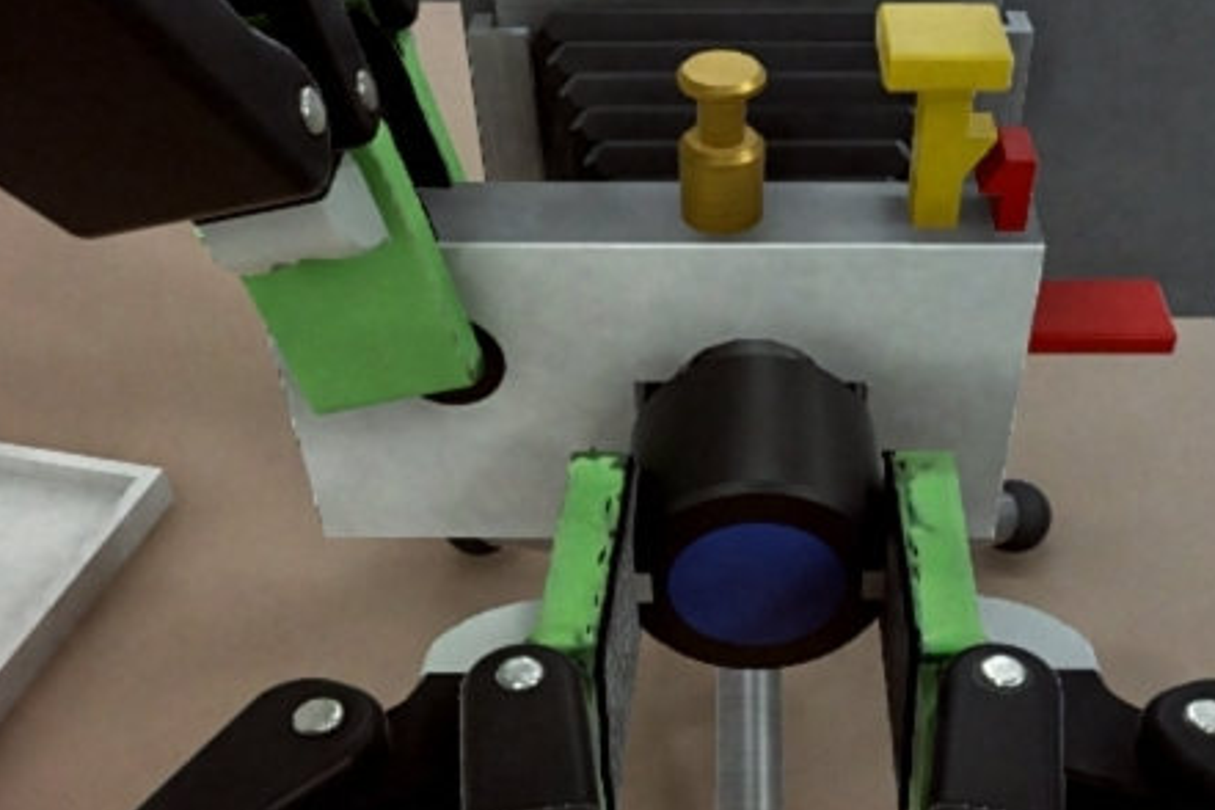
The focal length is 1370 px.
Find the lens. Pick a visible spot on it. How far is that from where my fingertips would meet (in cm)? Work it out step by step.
Where the fingertips would meet: at (756, 527), depth ≈ 17.6 cm
Lens: at (759, 546), depth ≈ 16.4 cm
Forward = object depth − fingertip depth = 16.4 − 17.6 = -1.2 cm
Right of the fingertips ≈ 0.0 cm
Down from the fingertips ≈ 0.2 cm
Straight-line distance = √(forward² + right² + down²) = √((-1.2)² + 0.0² + 0.2²) = 1.2 cm
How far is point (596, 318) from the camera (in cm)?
18.5
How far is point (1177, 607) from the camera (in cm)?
37.0
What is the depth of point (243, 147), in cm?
12.6
